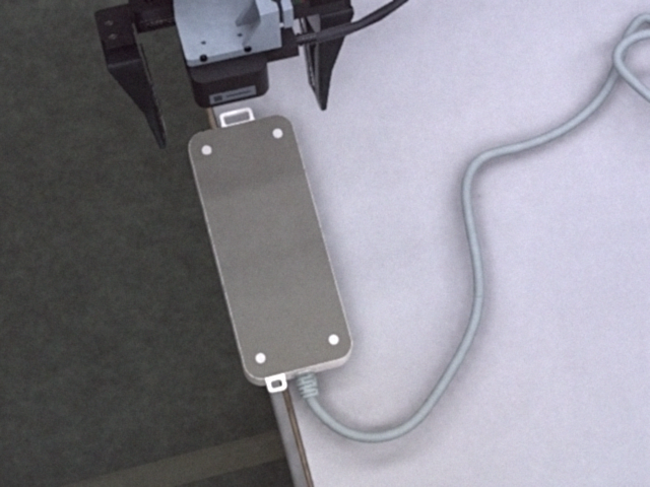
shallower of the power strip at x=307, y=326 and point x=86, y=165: The power strip at x=307, y=326
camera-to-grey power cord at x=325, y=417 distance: 91.6 cm
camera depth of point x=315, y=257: 93.2 cm
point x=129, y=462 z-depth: 155.5 cm
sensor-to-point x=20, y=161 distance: 163.0 cm
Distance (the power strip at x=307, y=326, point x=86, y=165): 76.8 cm
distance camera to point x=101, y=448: 155.7 cm
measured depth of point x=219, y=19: 79.2 cm
